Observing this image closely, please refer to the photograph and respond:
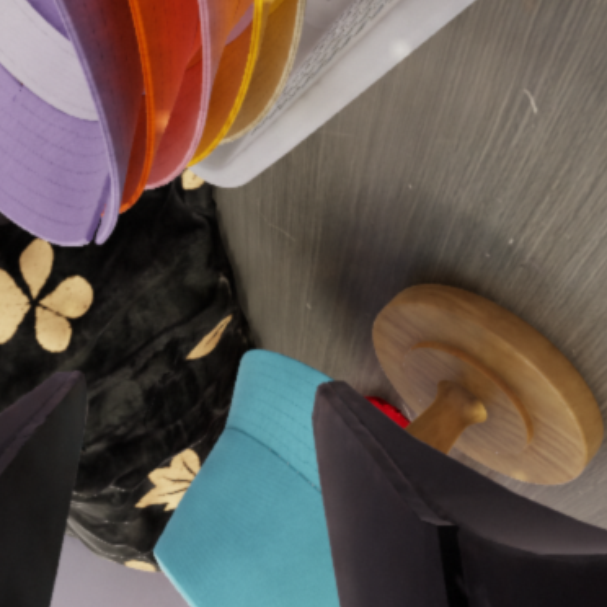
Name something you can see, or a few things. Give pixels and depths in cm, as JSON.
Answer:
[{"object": "wooden hat stand", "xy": [509, 398], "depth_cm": 42.9}]

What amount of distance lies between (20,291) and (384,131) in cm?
32.9

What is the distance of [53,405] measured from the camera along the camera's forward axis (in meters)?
0.12

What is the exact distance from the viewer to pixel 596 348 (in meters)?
0.39

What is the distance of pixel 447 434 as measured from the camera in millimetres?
444

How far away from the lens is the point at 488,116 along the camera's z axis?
13.05 inches

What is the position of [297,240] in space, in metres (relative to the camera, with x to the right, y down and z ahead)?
(-0.007, -0.051, 0.535)

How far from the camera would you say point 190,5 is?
6.70 inches

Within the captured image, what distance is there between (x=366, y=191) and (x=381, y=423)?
1.079 ft

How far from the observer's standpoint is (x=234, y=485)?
1.193 ft

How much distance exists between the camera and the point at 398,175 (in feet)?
1.32

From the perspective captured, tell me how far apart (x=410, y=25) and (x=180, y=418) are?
20.40 inches

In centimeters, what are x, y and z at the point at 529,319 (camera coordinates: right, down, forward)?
(12.6, 0.7, 41.1)

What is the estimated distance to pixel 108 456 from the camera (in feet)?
2.01

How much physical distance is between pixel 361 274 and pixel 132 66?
0.36m
